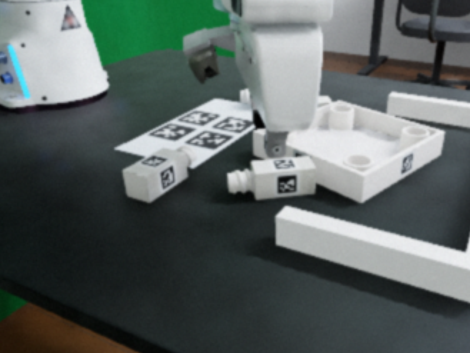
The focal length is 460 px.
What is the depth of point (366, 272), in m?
0.365
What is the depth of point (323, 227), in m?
0.366
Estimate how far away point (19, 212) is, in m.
0.438
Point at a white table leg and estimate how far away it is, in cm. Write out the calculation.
Pixel: (300, 169)
Edges: (227, 182), (315, 175)
Apparent span = sqrt((315 - 227)^2 + (182 - 175)^2) = 88 px
True span ≈ 8.9 cm
Depth = focal length * true span / apparent span = 460 * 8.9 / 88 = 46.5 cm
